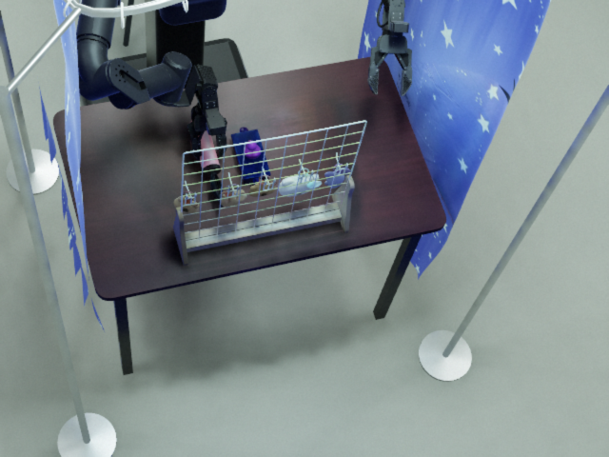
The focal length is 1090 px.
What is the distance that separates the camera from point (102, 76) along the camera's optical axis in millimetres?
2527

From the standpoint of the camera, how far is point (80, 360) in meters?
3.514

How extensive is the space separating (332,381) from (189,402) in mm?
470

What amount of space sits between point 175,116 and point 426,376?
1231mm

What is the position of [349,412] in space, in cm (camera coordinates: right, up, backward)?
(14.6, -59.7, -353.1)

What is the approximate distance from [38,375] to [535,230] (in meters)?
1.795

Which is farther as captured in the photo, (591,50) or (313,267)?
(591,50)

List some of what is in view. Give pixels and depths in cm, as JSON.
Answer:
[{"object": "white wire grid display rack", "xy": [291, 221], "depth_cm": 295.4}]

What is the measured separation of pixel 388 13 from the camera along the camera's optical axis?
2.872 metres

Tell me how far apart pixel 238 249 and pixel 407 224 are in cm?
47.9

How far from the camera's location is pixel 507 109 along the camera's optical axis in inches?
163.35

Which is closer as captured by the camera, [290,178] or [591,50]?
[290,178]

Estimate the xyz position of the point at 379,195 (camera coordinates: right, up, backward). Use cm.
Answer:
(20.9, 9.2, -305.6)

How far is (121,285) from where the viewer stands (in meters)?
2.849

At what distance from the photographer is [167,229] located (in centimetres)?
293.7

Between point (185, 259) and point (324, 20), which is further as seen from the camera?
point (324, 20)

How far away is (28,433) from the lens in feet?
11.115

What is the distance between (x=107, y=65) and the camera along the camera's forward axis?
8.289 ft
